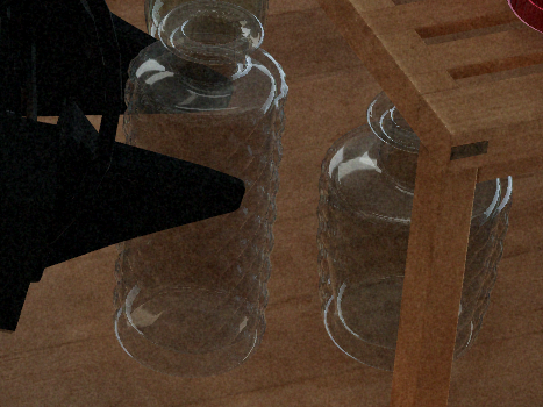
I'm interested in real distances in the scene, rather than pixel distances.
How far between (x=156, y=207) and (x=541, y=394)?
0.210 meters

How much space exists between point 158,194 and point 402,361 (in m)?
0.118

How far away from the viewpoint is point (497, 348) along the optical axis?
3.877 feet

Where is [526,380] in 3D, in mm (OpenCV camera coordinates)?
(97, 68, 1167)

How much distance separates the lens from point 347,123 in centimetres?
129.5

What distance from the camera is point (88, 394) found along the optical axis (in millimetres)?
1144

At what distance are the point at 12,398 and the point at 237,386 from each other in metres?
0.085

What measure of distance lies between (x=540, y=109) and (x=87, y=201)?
156 mm

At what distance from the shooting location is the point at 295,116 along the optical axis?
51.05 inches

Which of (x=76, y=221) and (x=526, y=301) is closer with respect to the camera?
(x=76, y=221)

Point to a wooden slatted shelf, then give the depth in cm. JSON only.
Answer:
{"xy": [527, 136], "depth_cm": 101.7}

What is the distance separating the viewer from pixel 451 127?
1.006m

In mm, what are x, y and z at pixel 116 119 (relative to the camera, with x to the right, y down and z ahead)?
(-50, -27, 977)

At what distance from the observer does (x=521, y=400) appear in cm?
115.8

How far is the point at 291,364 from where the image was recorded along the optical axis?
116.6cm

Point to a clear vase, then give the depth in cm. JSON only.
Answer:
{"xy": [195, 115], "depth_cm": 102.0}

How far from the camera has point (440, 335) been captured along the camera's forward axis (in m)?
1.061
